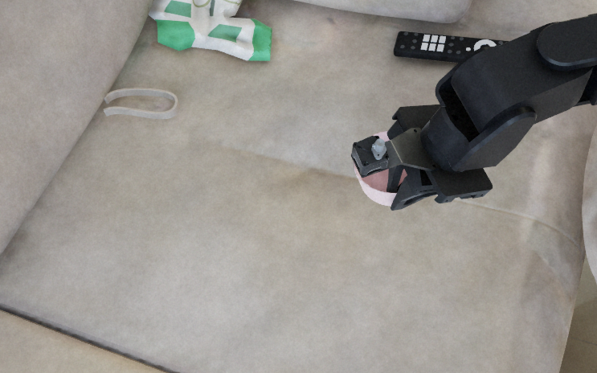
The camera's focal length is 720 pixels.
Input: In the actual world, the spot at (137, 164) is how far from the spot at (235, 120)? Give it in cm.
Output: 13.9 cm
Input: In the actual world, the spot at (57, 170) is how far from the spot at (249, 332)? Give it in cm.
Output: 34.0 cm
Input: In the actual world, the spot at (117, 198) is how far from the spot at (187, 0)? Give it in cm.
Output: 32.5 cm
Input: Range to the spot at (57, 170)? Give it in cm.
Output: 92.3 cm
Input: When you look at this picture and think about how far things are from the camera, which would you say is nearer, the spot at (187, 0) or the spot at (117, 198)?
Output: the spot at (117, 198)
